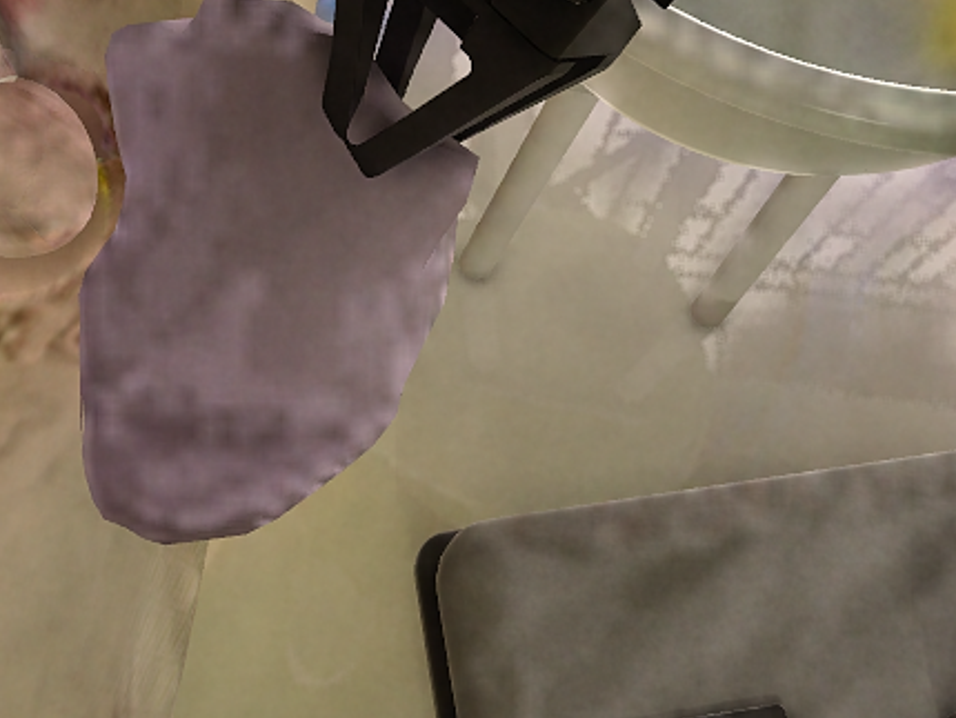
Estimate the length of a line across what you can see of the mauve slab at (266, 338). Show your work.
Real span ≈ 14.6 cm
Edges: (244, 535), (303, 9)
Span in pixels = √((303 − 244)² + (535 − 9)²) = 529 px
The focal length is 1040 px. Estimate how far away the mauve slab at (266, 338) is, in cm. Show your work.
Distance from the camera = focal length × real span ÷ span in pixels = 1040 × 14.6 ÷ 529 = 28.7 cm
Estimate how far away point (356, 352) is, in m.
0.288
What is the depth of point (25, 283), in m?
0.477
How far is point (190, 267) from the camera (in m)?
0.298
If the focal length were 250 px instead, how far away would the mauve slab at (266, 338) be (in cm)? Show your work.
Distance from the camera = focal length × real span ÷ span in pixels = 250 × 14.6 ÷ 529 = 6.9 cm
